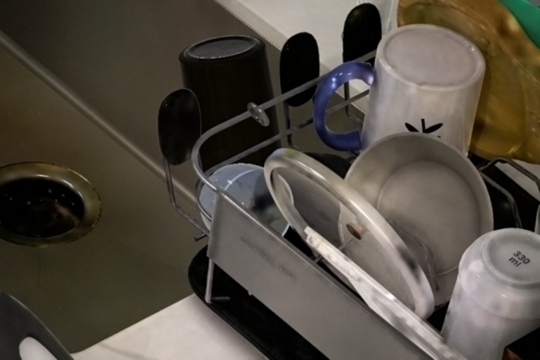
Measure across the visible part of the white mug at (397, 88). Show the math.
Real size ≈ 11.8 cm
Edges: (319, 86), (480, 91)
Apparent size = √((480 - 319)² + (91 - 86)²) = 161 px
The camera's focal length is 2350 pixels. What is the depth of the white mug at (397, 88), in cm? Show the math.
Depth = focal length × real size / apparent size = 2350 × 11.8 / 161 = 172.2 cm
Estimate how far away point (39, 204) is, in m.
2.22
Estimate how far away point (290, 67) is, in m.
1.76
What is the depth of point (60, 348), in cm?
123.9
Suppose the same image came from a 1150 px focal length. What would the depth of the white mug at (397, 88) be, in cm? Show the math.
Depth = focal length × real size / apparent size = 1150 × 11.8 / 161 = 84.3 cm
